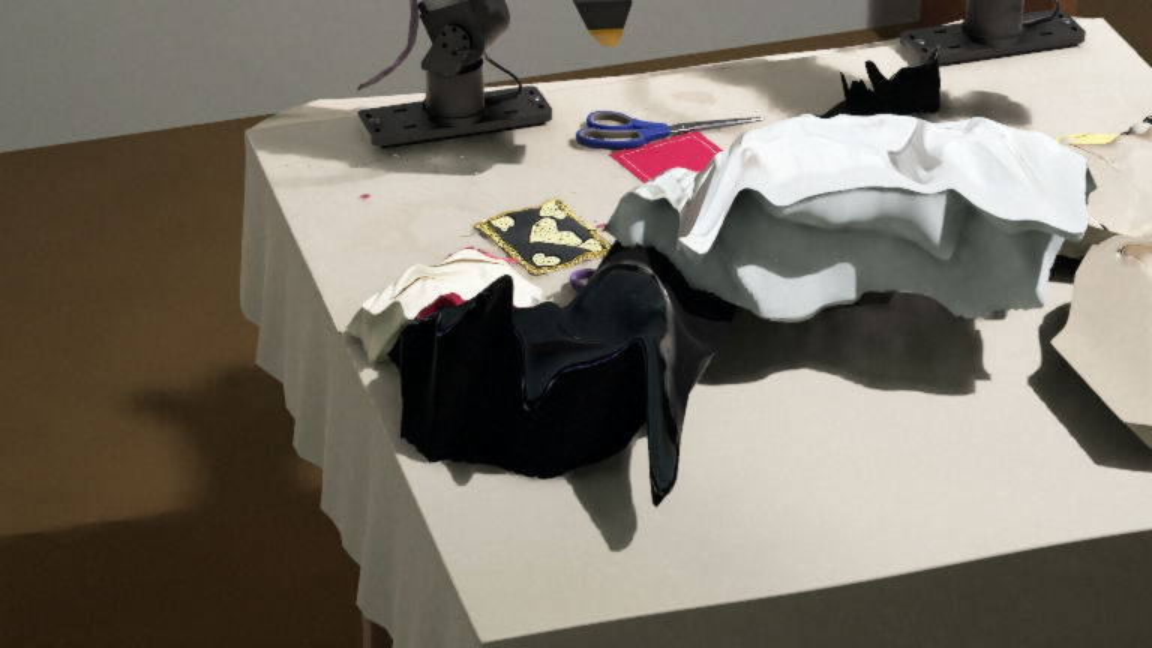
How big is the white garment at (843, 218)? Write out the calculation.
Real span: about 44.6 cm
Opposite edges: (610, 218), (1087, 218)
Span in the image = 1087 - 610 = 477 px
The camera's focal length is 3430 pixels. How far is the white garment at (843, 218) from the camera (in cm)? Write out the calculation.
Depth = focal length * real span / span in the image = 3430 * 44.6 / 477 = 320.7 cm
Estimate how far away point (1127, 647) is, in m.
3.027
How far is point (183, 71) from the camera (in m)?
5.217
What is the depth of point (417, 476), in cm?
305.1
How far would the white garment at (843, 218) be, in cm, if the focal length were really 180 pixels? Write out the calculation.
Depth = focal length * real span / span in the image = 180 * 44.6 / 477 = 16.8 cm
